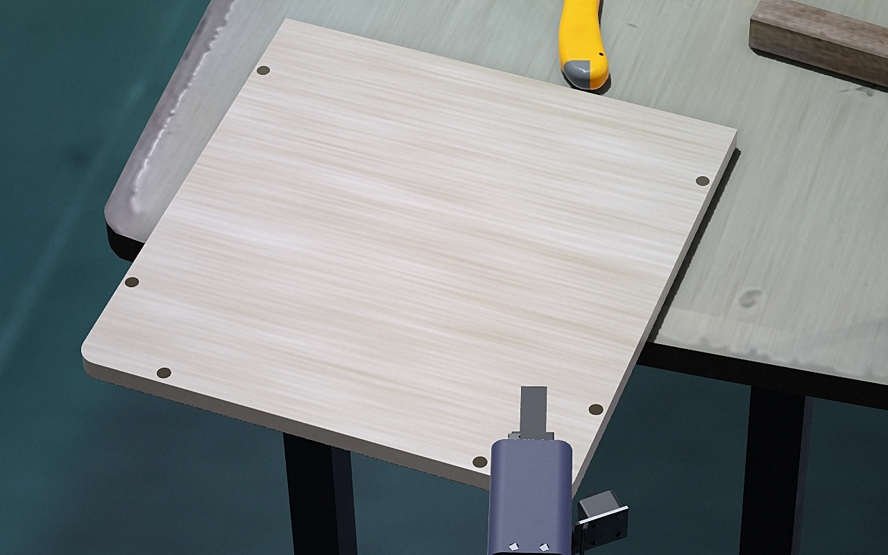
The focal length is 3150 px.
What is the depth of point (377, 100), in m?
2.255
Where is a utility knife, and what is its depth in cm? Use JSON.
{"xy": [583, 65], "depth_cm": 227.5}
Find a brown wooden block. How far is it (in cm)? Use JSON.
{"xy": [780, 24], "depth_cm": 228.3}
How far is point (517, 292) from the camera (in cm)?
212.3
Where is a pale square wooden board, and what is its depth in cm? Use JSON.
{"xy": [331, 275], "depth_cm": 213.8}
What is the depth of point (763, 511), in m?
2.374
